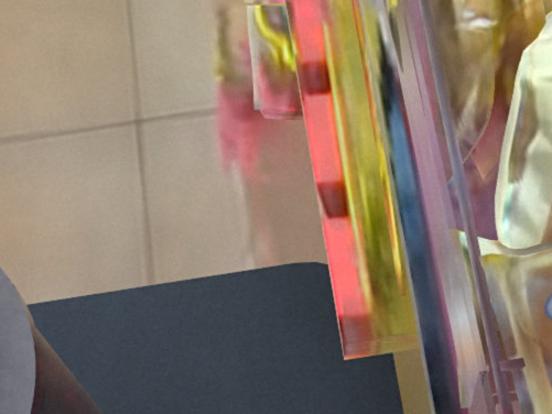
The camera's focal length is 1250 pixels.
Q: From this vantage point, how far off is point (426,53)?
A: 69.3 centimeters
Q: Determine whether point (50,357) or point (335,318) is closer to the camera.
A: Point (50,357)
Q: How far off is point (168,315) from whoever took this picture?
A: 116.1 centimeters
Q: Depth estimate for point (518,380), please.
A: 60.5 centimeters
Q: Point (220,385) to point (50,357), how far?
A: 55.4 centimeters
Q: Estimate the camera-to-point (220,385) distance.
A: 113.0 centimeters
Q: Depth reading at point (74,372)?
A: 114.6 centimeters
